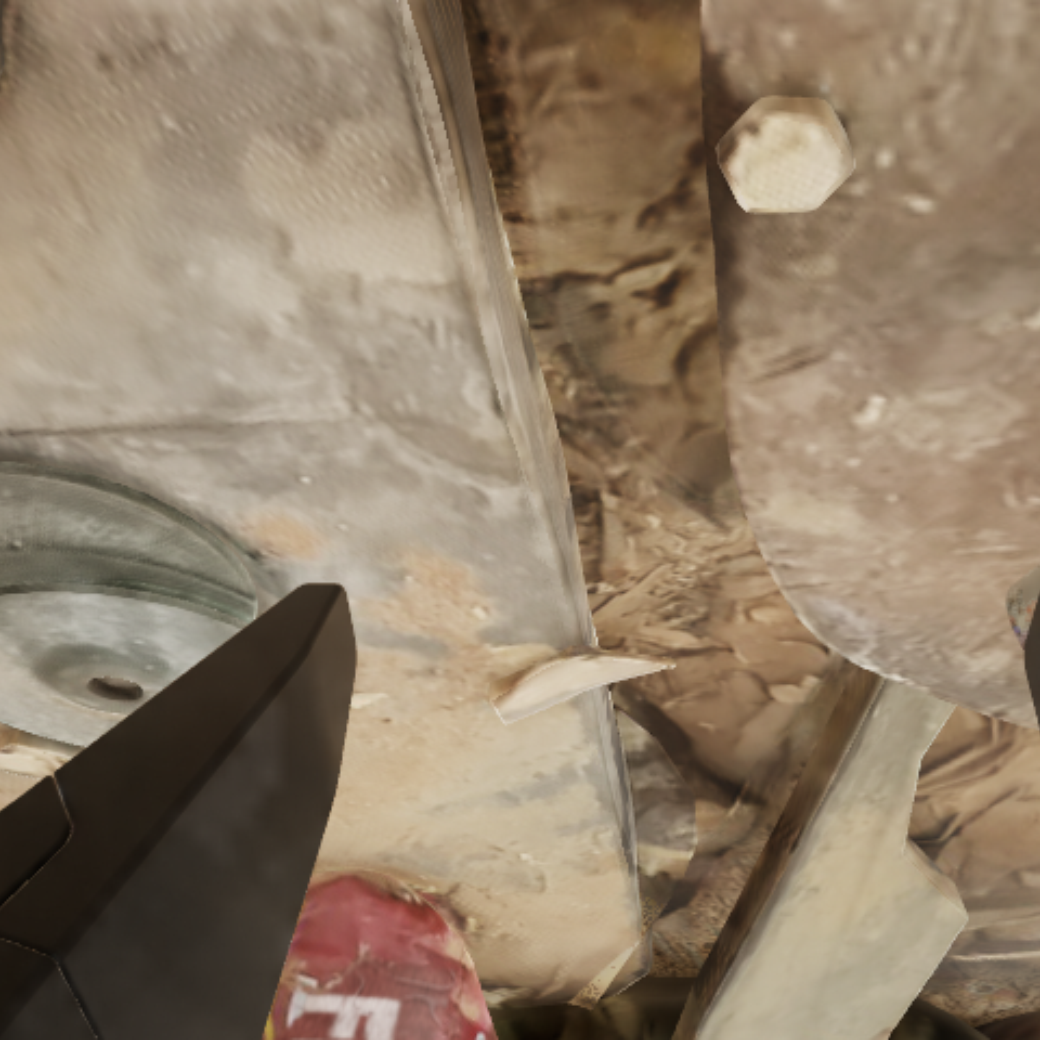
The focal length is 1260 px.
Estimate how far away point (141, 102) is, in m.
0.28
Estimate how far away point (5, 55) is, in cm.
26.8
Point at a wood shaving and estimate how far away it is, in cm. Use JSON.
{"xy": [581, 668], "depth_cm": 45.9}
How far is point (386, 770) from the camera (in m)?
0.55
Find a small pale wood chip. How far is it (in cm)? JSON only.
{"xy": [770, 146], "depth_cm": 18.7}
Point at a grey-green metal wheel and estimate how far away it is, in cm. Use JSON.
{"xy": [100, 536], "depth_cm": 39.9}
